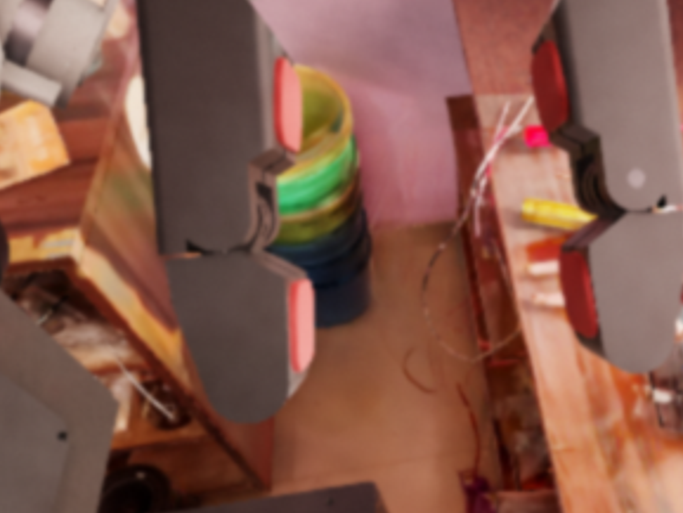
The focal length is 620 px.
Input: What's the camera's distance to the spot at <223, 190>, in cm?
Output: ~20.0 cm.
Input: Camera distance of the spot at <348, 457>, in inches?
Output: ~51.1 in.
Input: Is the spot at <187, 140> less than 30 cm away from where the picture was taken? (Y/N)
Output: Y.
